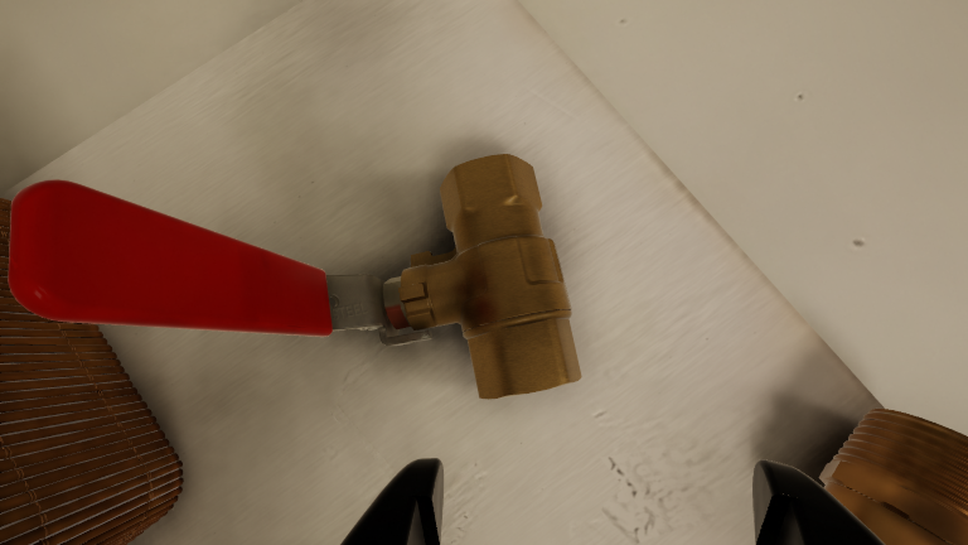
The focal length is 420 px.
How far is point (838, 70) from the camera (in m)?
0.152
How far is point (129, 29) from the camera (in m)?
0.160
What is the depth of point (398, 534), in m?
0.050
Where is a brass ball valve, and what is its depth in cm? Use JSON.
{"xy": [67, 278], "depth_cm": 4.5}
